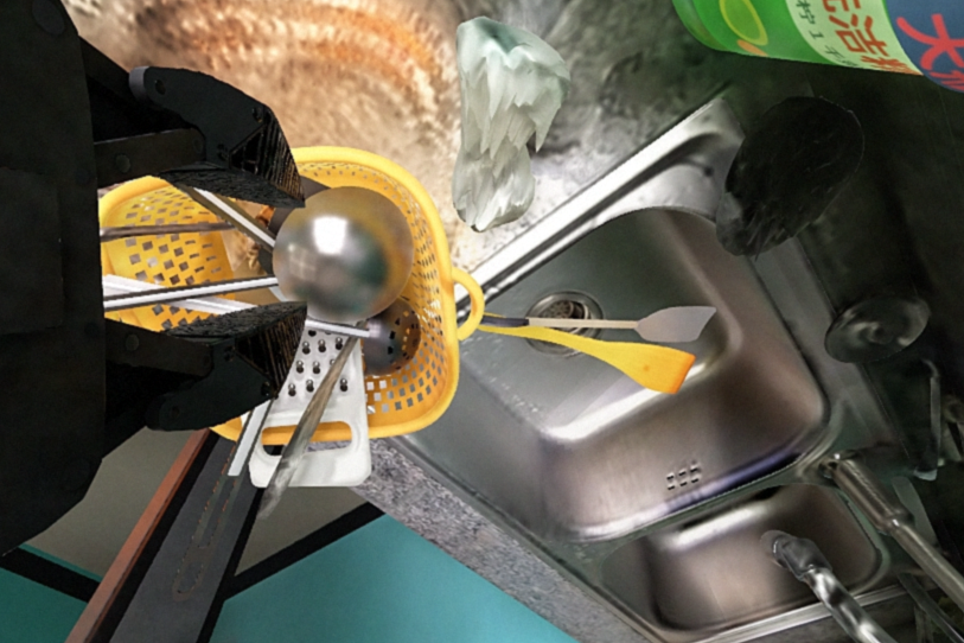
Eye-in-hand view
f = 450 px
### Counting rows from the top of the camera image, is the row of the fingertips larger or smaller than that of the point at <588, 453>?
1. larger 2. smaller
2

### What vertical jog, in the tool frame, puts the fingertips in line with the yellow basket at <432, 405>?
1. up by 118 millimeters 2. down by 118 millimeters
2

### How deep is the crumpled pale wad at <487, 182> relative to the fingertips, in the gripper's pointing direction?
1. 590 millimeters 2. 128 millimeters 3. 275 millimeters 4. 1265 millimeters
2

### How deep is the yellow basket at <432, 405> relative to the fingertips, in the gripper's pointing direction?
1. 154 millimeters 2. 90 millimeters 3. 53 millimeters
1

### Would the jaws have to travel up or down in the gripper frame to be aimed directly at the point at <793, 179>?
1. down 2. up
2

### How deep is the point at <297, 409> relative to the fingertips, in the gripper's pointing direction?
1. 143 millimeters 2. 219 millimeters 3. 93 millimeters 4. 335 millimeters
1

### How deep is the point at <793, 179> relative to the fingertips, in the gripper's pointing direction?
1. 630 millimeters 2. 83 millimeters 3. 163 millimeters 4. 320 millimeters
3

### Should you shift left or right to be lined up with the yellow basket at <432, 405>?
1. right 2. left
1

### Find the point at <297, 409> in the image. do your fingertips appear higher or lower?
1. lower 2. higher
2

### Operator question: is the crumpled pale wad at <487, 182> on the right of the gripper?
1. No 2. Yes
2

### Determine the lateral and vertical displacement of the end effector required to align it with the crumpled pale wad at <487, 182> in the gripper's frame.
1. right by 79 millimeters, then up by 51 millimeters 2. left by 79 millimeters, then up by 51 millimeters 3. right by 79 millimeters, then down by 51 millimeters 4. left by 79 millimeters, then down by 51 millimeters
1

